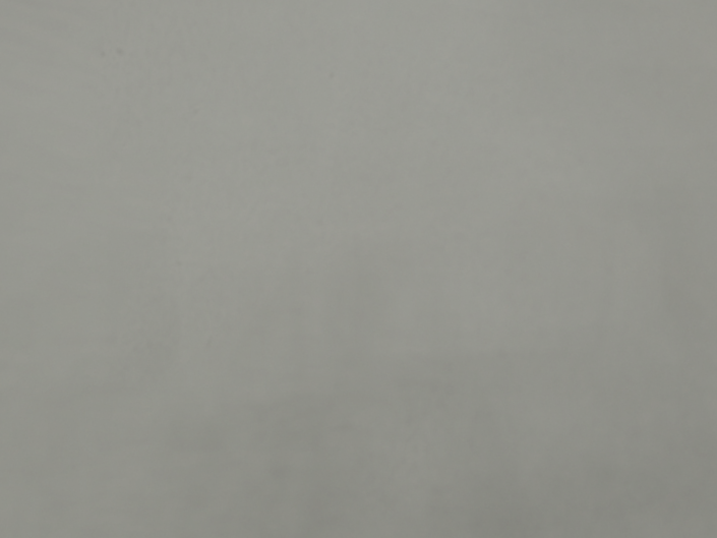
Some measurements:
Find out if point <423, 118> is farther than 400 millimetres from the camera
No

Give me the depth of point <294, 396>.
About 22.8 centimetres from the camera.

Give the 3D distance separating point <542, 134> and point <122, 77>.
14.0 centimetres or so.

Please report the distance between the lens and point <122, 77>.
The camera is 29.2 centimetres from point <122, 77>.

